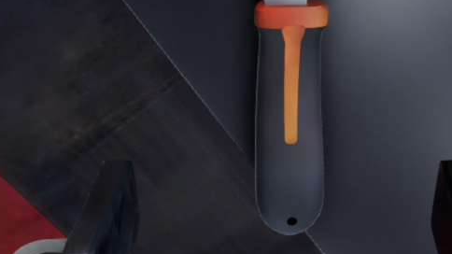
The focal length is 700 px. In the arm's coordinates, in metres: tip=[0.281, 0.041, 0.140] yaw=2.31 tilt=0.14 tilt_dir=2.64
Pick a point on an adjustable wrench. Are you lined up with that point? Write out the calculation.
Adjustable wrench: at (290, 18)
Where the gripper would land: (265, 80)
Error right in the picture: about 0.008 m
Error up in the picture: about 0.022 m
Picture right, in the arm's axes = (cos(yaw), sin(yaw)) = (cos(2.31), sin(2.31)) = (-0.674, 0.739)
Picture up, in the arm's axes = (-sin(yaw), cos(yaw)) = (-0.739, -0.674)
Move = error right * picture right + error up * picture up = 0.008 * (-0.674, 0.739) + 0.022 * (-0.739, -0.674) = (-0.022, -0.009) m
Goal = tip + move = (0.281, 0.041) + (-0.022, -0.009) = (0.259, 0.032) m
Length of the move = sqrt((-0.022)^2 + (-0.009)^2) = 0.024 m
Lined up (within 0.02 m)? 0.024 >= 0.02, so no
